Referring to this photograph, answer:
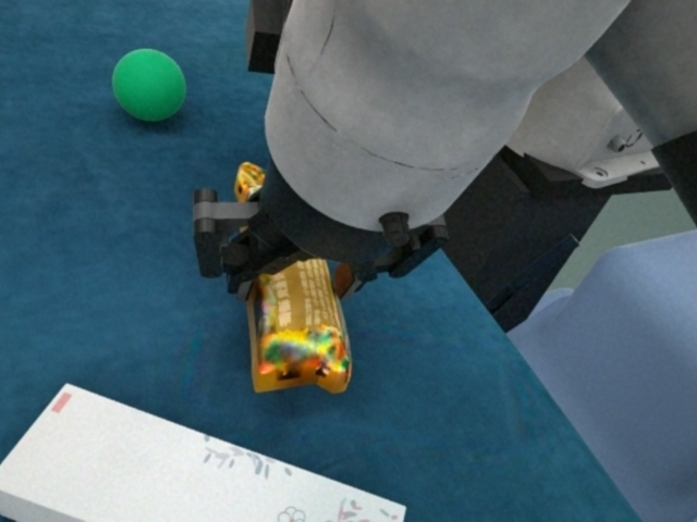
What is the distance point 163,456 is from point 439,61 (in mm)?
239

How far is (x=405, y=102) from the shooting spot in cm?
16.3

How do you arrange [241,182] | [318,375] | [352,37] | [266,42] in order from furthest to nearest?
[241,182] → [318,375] → [266,42] → [352,37]

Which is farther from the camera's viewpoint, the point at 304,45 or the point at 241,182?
the point at 241,182

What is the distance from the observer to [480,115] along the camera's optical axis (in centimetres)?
16.9

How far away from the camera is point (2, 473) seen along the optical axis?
0.883 ft

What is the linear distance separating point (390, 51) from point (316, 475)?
0.23 metres

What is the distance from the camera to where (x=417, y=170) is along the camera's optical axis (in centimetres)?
18.4

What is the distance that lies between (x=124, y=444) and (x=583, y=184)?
20.10 inches

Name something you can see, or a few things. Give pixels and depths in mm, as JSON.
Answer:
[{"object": "green ball", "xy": [148, 78], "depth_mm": 500}]

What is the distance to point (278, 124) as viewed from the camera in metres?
0.21

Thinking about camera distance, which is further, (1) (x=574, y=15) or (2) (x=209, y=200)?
(2) (x=209, y=200)

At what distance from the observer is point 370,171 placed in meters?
0.19

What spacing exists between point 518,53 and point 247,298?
0.26 m

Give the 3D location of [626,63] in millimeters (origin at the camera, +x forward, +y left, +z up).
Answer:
(180, -88, 62)

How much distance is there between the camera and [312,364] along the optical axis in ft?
1.10

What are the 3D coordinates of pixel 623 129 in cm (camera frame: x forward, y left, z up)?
(59.8, -28.8, 13.8)

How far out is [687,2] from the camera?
6.15 inches
